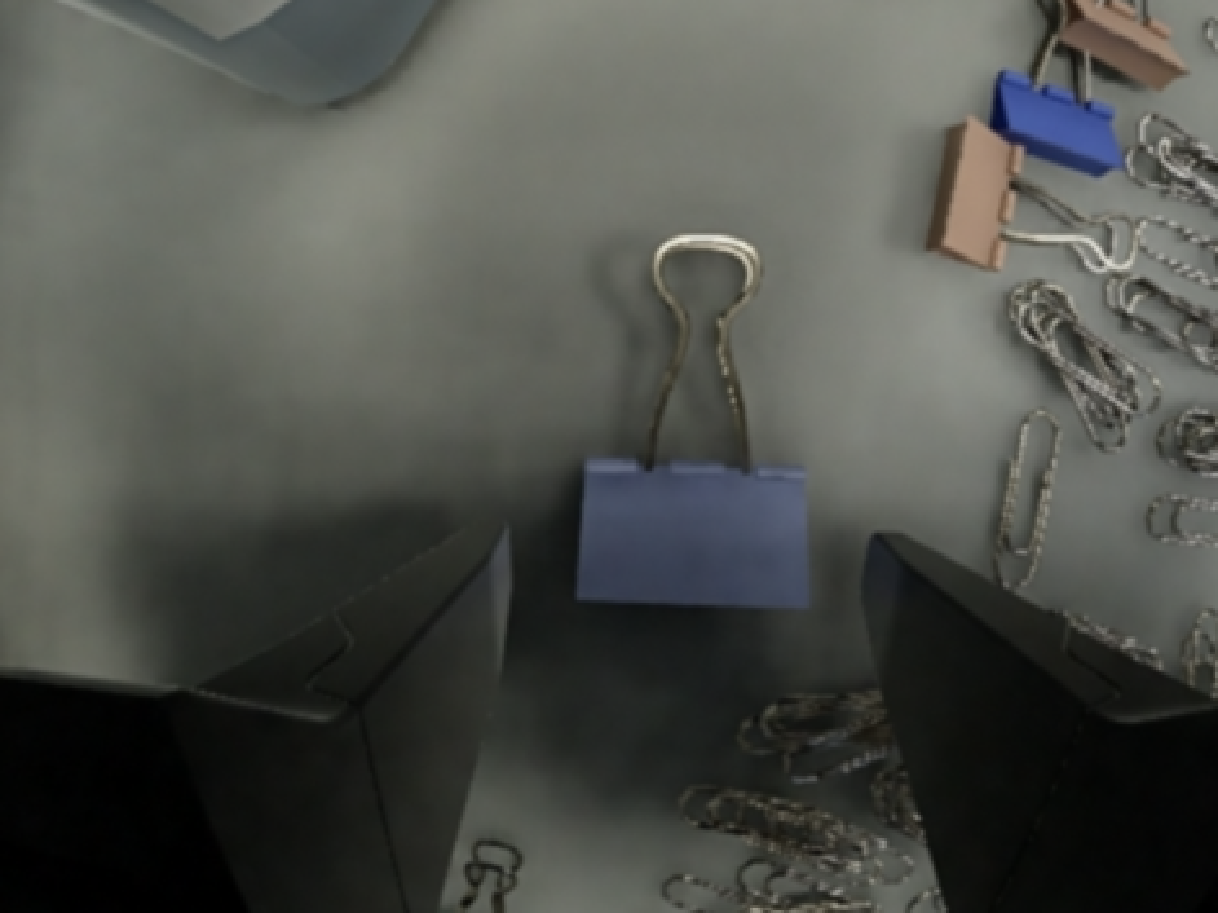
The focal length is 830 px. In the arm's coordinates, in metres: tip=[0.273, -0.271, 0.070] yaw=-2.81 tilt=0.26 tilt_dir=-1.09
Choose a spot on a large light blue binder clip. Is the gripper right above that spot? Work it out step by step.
Large light blue binder clip: pixel (624, 528)
Where the gripper would land: (688, 557)
Offset right in the image ≈ -0.009 m
Offset up in the image ≈ 0.004 m
Image right, in the arm's axes = (cos(yaw), sin(yaw)) = (cos(-2.81), sin(-2.81)) = (-0.946, -0.326)
Image up, in the arm's axes = (-sin(yaw), cos(yaw)) = (0.326, -0.946)
Move = offset right × image right + offset up × image up = -0.009 × (-0.946, -0.326) + 0.004 × (0.326, -0.946) = (0.010, -0.001) m
Target = tip + move = (0.273, -0.271) + (0.010, -0.001) = (0.283, -0.272) m
Length of the move = √(0.010² + (-0.001)²) = 0.010 m
Lined up (within 0.02 m)? 0.010 < 0.02, so yes
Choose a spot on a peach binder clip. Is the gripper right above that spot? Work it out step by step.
Peach binder clip: pixel (958, 223)
Where the gripper would land: (688, 557)
Offset right in the image ≈ 0.037 m
Offset up in the image ≈ 0.050 m
Image right, in the arm's axes = (cos(yaw), sin(yaw)) = (cos(-2.81), sin(-2.81)) = (-0.946, -0.326)
Image up, in the arm's axes = (-sin(yaw), cos(yaw)) = (0.326, -0.946)
Move = offset right × image right + offset up × image up = 0.037 × (-0.946, -0.326) + 0.050 × (0.326, -0.946) = (-0.019, -0.059) m
Target = tip + move = (0.273, -0.271) + (-0.019, -0.059) = (0.254, -0.330) m
Length of the move = √((-0.019)² + (-0.059)²) = 0.062 m
Lined up (within 0.02 m)? 0.062 ≥ 0.02, so no
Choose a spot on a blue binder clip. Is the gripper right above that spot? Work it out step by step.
Blue binder clip: pixel (1025, 125)
Where the gripper would land: (688, 557)
Offset right in the image ≈ 0.048 m
Offset up in the image ≈ 0.066 m
Image right, in the arm's axes = (cos(yaw), sin(yaw)) = (cos(-2.81), sin(-2.81)) = (-0.946, -0.326)
Image up, in the arm's axes = (-sin(yaw), cos(yaw)) = (0.326, -0.946)
Move = offset right × image right + offset up × image up = 0.048 × (-0.946, -0.326) + 0.066 × (0.326, -0.946) = (-0.024, -0.078) m
Target = tip + move = (0.273, -0.271) + (-0.024, -0.078) = (0.249, -0.349) m
Length of the move = √((-0.024)² + (-0.078)²) = 0.082 m
Lined up (within 0.02 m)? 0.082 ≥ 0.02, so no
